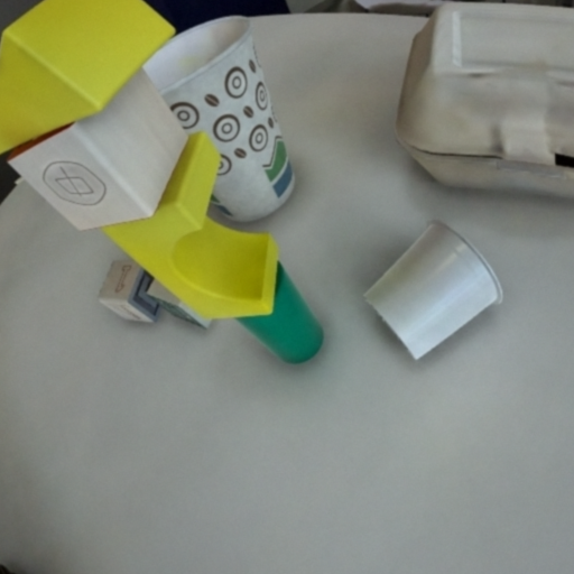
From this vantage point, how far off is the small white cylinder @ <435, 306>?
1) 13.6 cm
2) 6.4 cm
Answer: 1
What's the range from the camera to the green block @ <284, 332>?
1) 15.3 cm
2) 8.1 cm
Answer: 1
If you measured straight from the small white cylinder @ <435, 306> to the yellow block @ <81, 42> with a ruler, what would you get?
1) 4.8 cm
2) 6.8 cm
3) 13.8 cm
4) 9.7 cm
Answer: 3
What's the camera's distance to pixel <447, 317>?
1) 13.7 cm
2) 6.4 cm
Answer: 1
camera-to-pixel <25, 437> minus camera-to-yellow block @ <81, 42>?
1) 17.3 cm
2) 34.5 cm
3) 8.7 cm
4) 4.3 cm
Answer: 1
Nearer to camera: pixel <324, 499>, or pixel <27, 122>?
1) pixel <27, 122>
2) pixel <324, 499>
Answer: 1
